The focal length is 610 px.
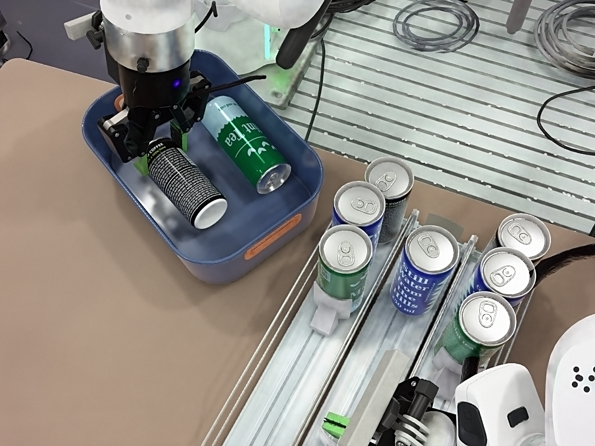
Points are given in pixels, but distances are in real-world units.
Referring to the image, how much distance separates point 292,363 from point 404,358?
25.4 cm

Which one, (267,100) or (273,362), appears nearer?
(273,362)

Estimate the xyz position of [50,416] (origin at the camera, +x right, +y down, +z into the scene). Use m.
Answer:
(-0.270, 0.212, 0.673)

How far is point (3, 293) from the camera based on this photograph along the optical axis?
2.426 feet

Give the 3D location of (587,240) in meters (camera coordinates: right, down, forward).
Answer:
(0.357, 0.022, 0.756)

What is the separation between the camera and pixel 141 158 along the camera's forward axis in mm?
730

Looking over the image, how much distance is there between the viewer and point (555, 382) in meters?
0.383

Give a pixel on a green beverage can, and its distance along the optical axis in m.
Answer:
(488, 331), 0.562 m

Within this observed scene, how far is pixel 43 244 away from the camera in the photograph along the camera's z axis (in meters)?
0.768

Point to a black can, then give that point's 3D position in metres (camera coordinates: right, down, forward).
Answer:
(172, 182), at (-0.149, -0.048, 0.732)

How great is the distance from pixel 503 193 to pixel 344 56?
0.360 metres

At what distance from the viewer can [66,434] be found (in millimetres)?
664

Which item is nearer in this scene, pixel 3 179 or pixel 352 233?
pixel 352 233

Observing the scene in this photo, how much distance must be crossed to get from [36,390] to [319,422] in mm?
317

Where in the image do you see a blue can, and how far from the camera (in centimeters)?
[439,254], 59.7 centimeters

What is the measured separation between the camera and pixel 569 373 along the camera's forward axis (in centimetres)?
37.9

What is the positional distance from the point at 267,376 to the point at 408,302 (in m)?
0.175

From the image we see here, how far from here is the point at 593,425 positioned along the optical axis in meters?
0.358

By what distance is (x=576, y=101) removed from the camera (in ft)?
3.334

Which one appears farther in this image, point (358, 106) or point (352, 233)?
point (358, 106)
